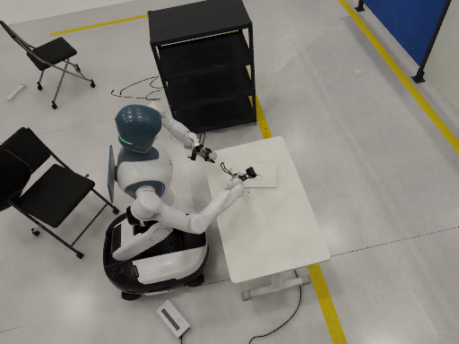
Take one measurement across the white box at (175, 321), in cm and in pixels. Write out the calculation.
Actual span ≈ 25.9 cm
Edge pixels: (162, 304), (185, 334)
Apparent span = √((185 - 162)² + (334 - 304)²) = 38 px
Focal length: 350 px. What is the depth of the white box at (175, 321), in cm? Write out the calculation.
Depth = focal length × actual span / apparent span = 350 × 25.9 / 38 = 238.6 cm
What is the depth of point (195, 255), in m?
2.35
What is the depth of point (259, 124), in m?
3.52
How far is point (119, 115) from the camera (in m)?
1.54
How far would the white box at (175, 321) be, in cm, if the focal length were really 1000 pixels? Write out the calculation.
Depth = focal length × actual span / apparent span = 1000 × 25.9 / 38 = 681.6 cm
